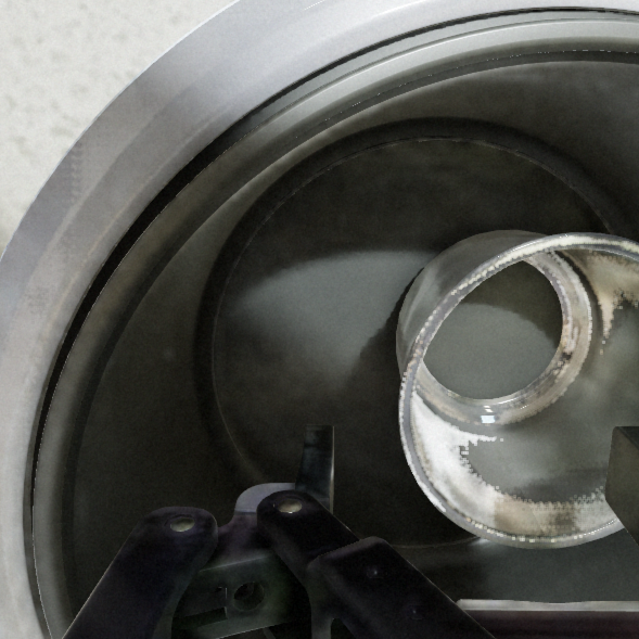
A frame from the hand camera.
(1) Check whether the distance from the camera to the surface at (153, 66) exceeds 2.6 inches.
Solution: yes
(2) Give me the range from the camera to the small metal bowl located at (491, 472). I need it in inches.
Solution: Approximately 9.5 inches.
(3) Find the depth of the surface at (584, 533). I need it in inches.
Solution: Approximately 8.2 inches.
